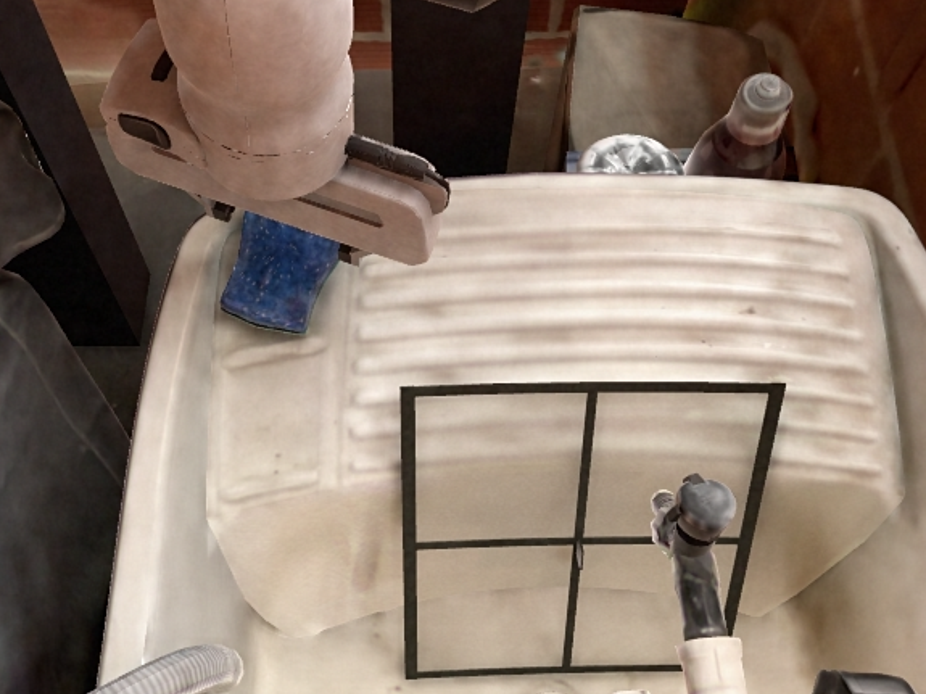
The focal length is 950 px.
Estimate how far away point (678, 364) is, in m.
0.679
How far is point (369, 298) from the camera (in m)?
0.678
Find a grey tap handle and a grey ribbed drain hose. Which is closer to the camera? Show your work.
Grey tap handle: pixel (704, 517), depth ≈ 40.0 cm
Grey ribbed drain hose: pixel (195, 670), depth ≈ 49.0 cm
Depths: 40.0 < 49.0
Answer: grey tap handle
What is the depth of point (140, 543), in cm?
54.2
